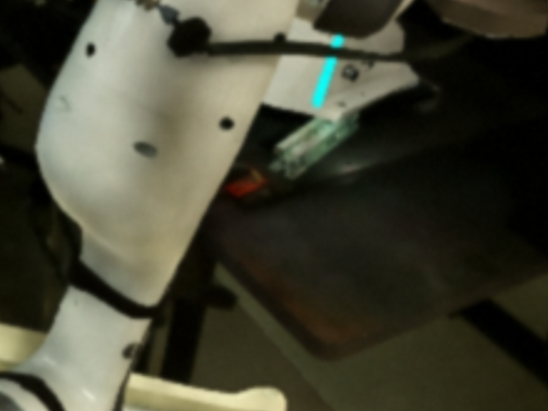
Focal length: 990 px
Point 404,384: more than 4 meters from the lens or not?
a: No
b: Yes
a
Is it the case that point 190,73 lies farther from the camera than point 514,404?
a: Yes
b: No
b
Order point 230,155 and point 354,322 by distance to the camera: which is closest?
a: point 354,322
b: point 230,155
b
